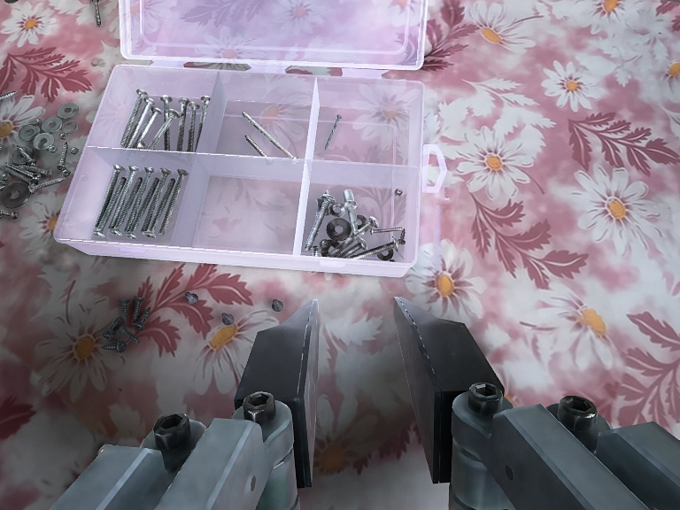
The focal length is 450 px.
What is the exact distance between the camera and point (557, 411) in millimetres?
70

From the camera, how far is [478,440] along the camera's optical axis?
0.068 meters

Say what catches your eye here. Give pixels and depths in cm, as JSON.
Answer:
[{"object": "large grey washer", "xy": [20, 188], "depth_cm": 35.0}, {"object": "screw", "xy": [307, 247], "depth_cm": 32.2}]

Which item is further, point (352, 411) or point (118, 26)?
point (118, 26)

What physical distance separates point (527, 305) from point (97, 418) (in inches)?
11.67

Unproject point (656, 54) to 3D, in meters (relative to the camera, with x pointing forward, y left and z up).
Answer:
(0.404, -0.286, 0.181)

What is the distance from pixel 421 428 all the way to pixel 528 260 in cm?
26.3

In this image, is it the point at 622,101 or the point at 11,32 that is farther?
the point at 11,32

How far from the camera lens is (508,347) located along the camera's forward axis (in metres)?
0.303

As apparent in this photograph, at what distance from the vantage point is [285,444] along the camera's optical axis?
0.232ft

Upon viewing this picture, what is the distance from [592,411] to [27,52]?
51.4cm

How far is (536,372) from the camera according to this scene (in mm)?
297

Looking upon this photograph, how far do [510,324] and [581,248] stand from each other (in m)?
0.084

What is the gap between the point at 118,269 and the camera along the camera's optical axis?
12.84 inches

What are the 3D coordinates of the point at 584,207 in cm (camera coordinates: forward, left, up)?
(34.4, -18.8, 3.6)

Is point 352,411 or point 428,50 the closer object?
point 352,411

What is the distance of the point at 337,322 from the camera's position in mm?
310

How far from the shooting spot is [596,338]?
0.305 metres
